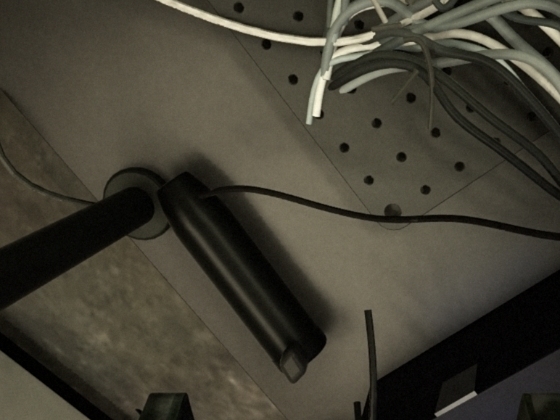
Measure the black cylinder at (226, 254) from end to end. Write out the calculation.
Real size: about 14.8 cm
Endpoints: (170, 180), (309, 362)
Size in the image = sqrt((309 - 170)^2 + (362 - 180)^2) = 229 px
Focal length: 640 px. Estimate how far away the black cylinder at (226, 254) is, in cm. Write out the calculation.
Distance from the camera = focal length * real size / size in the image = 640 * 14.8 / 229 = 41.4 cm
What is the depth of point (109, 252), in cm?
139.2
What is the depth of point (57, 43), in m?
0.415
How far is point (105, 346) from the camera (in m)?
1.491
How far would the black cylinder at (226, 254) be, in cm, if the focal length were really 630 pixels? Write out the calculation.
Distance from the camera = focal length * real size / size in the image = 630 * 14.8 / 229 = 40.7 cm
